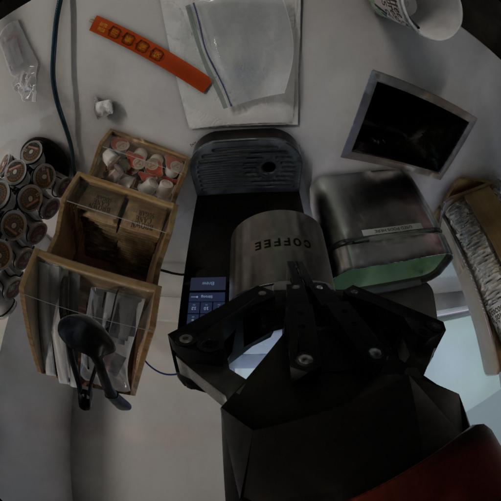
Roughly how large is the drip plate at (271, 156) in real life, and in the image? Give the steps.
True size ≈ 19.6 cm
Edge pixels: (189, 168), (302, 163)
Size in pixels = √((302 − 189)² + (168 − 163)²) = 113 px
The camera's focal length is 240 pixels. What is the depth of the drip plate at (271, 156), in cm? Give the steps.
Distance from the camera = focal length × true size ÷ size in pixels = 240 × 19.6 ÷ 113 = 41.6 cm
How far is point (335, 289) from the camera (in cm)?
43.8
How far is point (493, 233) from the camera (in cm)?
35.7
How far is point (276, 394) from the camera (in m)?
0.065
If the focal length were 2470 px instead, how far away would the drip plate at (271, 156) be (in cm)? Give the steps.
Distance from the camera = focal length × true size ÷ size in pixels = 2470 × 19.6 ÷ 113 = 428.4 cm
